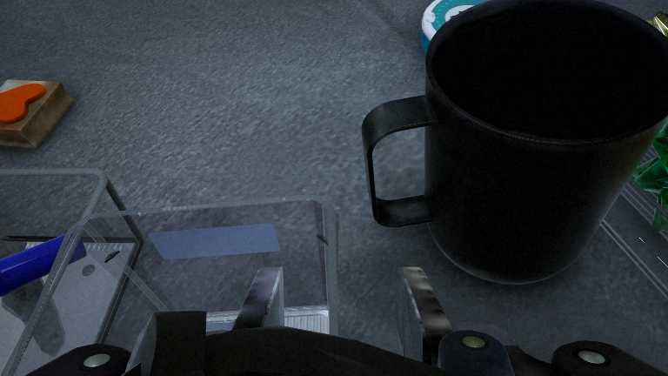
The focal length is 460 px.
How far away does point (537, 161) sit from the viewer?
143 millimetres

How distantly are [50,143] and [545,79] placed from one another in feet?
1.044

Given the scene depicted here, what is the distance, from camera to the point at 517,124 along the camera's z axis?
9.13 inches

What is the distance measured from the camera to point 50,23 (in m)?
0.434

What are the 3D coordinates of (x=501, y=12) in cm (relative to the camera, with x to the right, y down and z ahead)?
(6.8, -7.1, 18.9)

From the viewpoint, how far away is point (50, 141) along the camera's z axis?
0.328 meters

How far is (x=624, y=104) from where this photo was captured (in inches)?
7.21

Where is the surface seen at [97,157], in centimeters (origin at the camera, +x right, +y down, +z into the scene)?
(-15.8, -2.0, 31.1)

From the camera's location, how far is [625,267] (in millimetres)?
221

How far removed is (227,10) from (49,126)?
0.175 meters

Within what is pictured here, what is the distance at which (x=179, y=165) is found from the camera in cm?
29.5

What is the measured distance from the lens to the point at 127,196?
0.287 meters

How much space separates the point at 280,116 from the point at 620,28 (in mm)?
203

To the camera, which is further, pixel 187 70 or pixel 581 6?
pixel 187 70

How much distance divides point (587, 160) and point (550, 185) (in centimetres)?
1.4

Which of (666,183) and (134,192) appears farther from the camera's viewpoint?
(134,192)

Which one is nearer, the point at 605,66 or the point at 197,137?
the point at 605,66
